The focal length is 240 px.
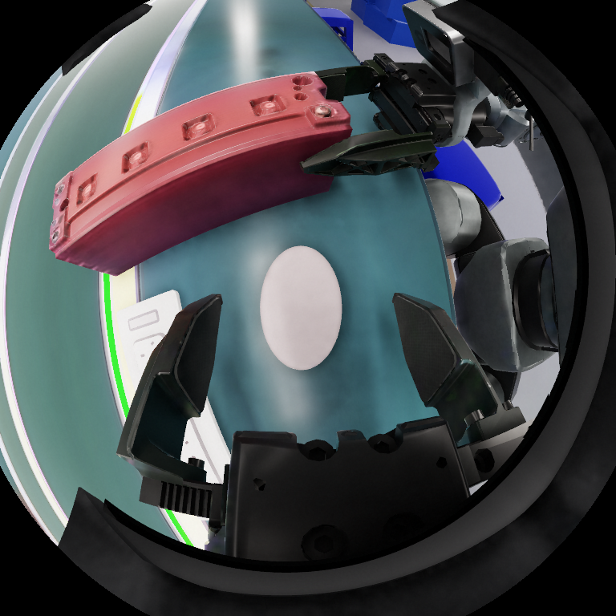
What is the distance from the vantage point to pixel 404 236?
157 millimetres

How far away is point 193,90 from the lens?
156 mm

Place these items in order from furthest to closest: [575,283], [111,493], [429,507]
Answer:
[111,493] > [575,283] > [429,507]

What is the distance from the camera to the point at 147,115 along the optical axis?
0.496ft

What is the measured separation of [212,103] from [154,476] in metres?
0.16

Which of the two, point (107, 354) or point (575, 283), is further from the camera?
point (107, 354)

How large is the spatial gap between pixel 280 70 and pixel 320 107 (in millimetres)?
180

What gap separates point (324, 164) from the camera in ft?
0.36

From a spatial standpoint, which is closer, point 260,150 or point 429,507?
point 429,507

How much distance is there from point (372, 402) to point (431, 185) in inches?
9.02

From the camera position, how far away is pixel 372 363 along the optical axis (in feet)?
0.49

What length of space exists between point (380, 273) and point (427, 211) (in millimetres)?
70

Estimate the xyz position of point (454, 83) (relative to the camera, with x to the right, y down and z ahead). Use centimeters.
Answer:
(7.5, -11.6, 6.6)

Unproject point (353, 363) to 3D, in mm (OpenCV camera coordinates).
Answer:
(29, 36, 149)

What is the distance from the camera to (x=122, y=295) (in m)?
0.14

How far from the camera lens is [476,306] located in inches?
7.74

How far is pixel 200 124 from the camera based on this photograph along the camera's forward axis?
85 mm
